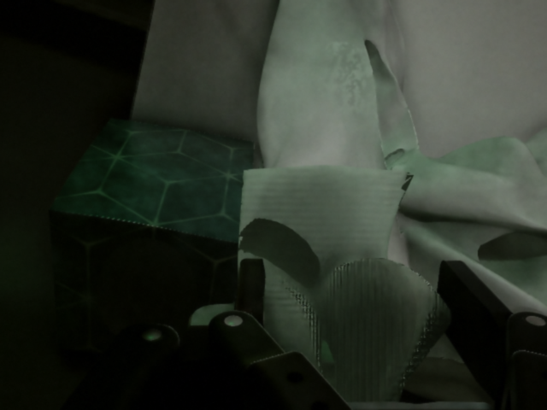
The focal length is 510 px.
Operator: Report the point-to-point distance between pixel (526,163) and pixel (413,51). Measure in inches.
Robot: around 4.9 inches
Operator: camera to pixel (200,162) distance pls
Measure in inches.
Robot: around 13.5 inches
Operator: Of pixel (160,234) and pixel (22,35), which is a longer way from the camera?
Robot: pixel (22,35)
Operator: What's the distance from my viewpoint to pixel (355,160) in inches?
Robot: around 13.1 inches
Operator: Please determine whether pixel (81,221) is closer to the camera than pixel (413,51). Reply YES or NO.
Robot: YES
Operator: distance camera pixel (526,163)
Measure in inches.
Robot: around 10.8 inches
